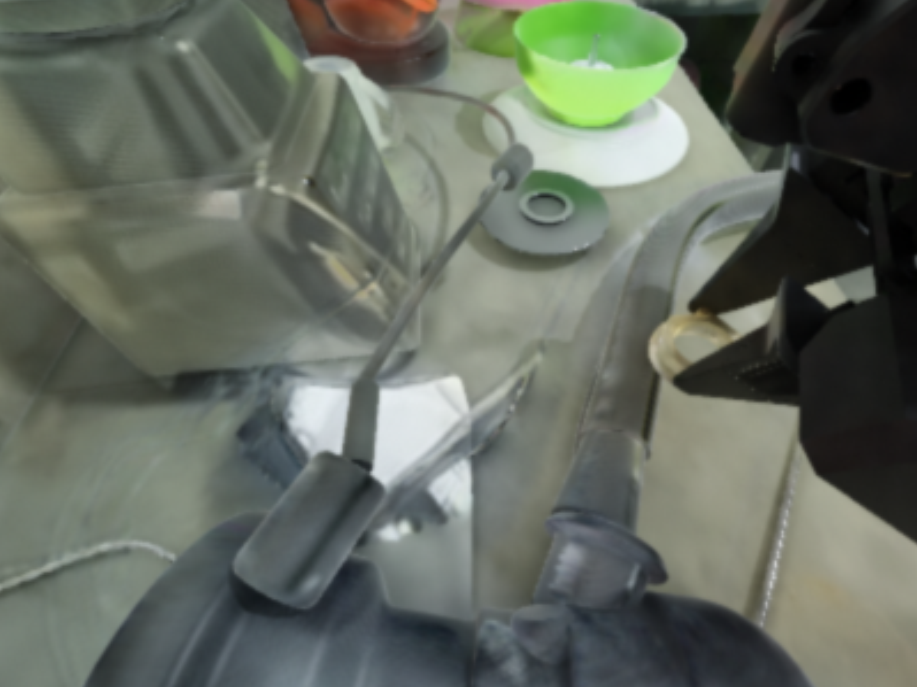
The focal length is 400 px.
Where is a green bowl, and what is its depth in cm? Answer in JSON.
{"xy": [538, 44], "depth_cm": 41.8}
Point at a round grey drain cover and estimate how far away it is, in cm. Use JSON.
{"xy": [502, 224], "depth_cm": 32.6}
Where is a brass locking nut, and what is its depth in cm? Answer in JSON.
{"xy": [663, 357], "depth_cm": 19.4}
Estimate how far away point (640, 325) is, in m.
0.227
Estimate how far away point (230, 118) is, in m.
0.164
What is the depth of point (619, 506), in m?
0.165
